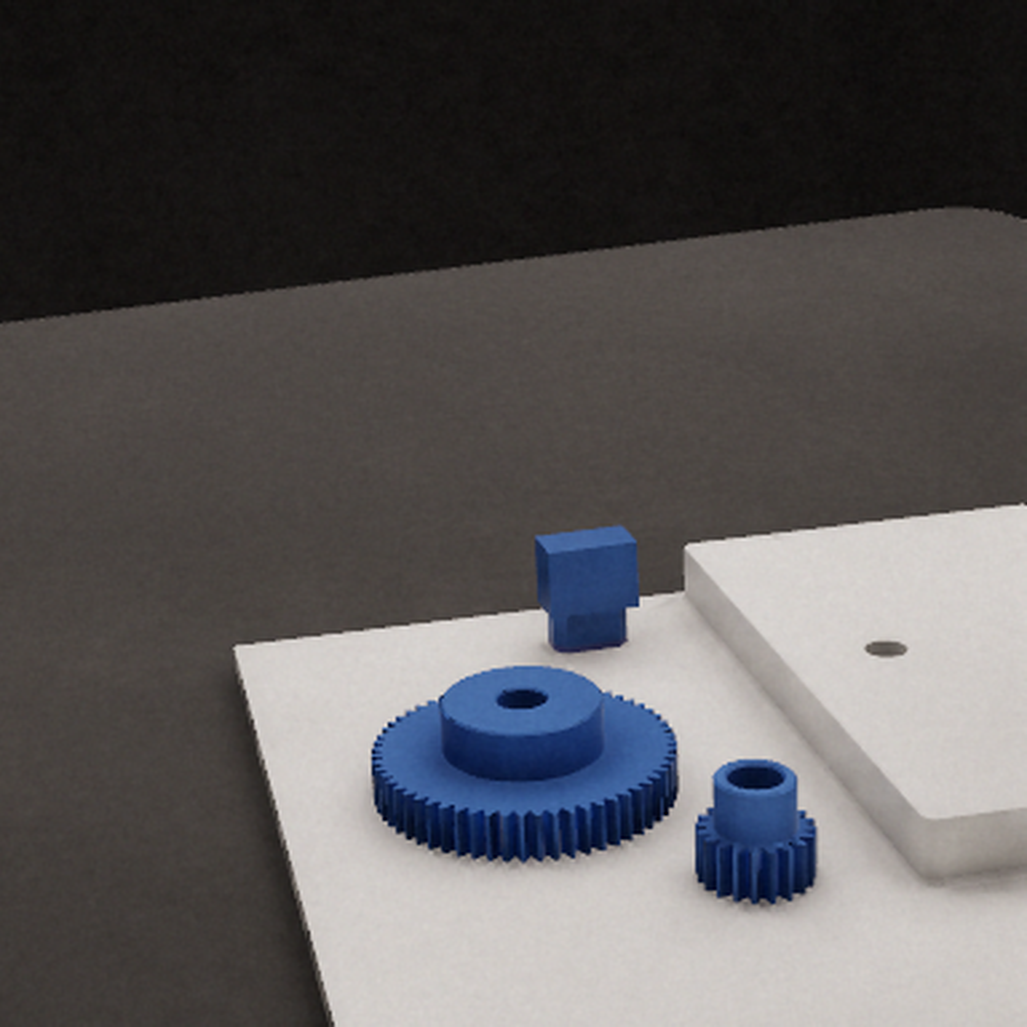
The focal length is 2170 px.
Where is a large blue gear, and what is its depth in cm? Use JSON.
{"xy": [549, 776], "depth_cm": 42.7}
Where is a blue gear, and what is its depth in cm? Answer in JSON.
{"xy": [776, 841], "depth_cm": 39.6}
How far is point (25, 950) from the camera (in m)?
0.41
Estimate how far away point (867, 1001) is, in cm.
36.4
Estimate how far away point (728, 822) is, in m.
0.40
